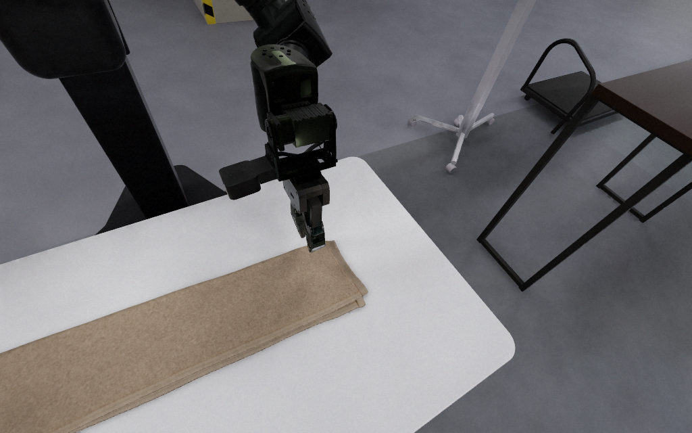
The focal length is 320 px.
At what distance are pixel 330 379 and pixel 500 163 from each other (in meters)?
2.08

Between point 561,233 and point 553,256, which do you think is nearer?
point 553,256

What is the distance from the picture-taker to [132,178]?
1.03 m

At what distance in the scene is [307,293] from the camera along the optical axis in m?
0.62

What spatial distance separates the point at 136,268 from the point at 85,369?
0.18 metres

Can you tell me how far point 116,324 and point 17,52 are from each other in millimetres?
511

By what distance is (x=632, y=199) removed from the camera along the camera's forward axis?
3.454 feet

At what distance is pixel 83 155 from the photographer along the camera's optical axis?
1.82m

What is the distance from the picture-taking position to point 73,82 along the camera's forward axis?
77.1 centimetres

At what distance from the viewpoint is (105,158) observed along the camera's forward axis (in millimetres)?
1825

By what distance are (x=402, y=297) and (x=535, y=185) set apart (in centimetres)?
186.4

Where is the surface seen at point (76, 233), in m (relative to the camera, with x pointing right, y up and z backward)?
(-1.285, -0.079, -1.519)

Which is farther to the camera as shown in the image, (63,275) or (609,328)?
(609,328)

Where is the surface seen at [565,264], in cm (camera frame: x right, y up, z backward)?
(118.8, -25.7, -171.9)

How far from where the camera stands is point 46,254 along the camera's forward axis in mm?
623

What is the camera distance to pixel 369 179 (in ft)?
2.77

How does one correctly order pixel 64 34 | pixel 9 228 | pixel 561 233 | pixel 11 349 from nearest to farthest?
1. pixel 11 349
2. pixel 64 34
3. pixel 9 228
4. pixel 561 233
